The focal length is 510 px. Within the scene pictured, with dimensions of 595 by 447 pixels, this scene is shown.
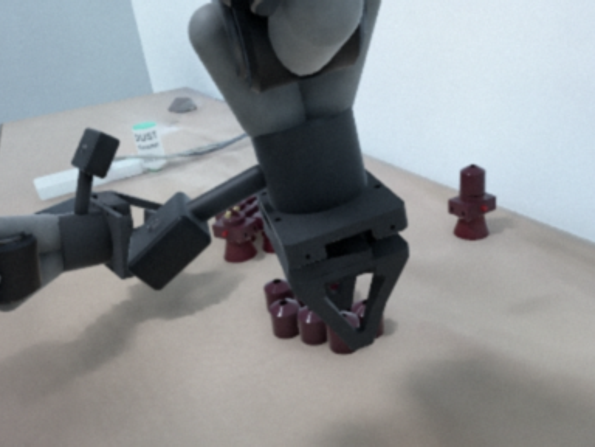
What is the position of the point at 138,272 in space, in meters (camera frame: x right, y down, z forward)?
(-0.081, 0.025, 0.261)

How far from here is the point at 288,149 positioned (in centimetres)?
25.0

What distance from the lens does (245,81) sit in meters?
0.23

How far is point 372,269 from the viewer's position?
27.4 cm

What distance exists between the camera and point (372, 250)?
0.27 m

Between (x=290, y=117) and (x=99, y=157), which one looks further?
(x=99, y=157)

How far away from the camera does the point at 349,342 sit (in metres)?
0.31

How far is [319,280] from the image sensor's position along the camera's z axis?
0.862ft

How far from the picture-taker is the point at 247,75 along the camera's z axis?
8.70 inches

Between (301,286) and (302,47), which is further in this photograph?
(301,286)

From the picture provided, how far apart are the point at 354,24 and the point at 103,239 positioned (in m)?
0.41

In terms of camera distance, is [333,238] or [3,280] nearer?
[333,238]

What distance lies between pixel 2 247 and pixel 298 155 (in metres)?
0.30

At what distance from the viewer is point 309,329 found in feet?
1.52

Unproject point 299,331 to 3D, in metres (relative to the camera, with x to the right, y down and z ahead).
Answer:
(0.002, 0.101, 0.476)

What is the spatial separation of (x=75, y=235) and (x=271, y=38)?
14.50 inches

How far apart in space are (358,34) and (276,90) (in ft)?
0.16
